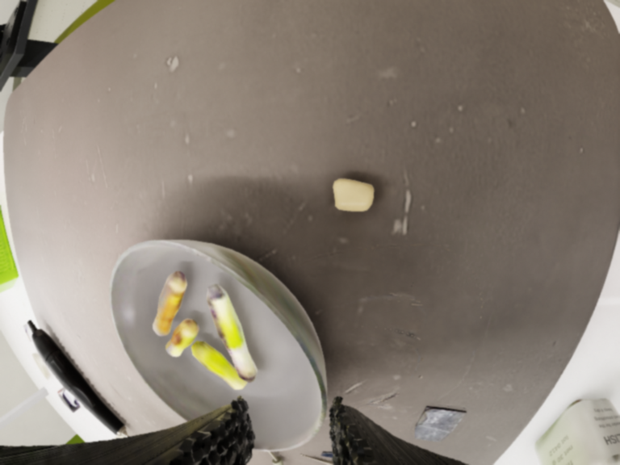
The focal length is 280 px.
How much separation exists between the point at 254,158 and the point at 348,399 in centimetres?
9.9

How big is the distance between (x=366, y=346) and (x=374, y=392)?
2.4cm

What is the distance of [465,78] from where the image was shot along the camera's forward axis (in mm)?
60

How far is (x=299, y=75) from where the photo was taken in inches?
2.90

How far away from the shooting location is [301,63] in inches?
2.85

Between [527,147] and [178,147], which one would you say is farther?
[178,147]

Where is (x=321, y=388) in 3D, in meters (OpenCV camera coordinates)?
(0.003, 0.042, 0.066)

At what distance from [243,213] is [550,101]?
0.11 m

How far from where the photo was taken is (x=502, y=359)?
3.00 inches

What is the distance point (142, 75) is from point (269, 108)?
67 millimetres

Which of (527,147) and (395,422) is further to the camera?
(395,422)

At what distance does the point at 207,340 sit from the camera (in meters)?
0.11

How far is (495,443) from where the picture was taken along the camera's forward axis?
3.36 inches

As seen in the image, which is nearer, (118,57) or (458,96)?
(458,96)

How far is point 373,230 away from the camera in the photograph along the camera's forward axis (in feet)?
0.26

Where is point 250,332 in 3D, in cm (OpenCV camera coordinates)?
(-2.2, 3.8, 9.8)

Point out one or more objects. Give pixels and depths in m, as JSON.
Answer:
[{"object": "black rotary handpiece", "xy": [71, 376], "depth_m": 0.193}, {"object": "single denture tooth", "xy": [357, 200], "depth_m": 0.073}]

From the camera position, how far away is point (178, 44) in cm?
8.1
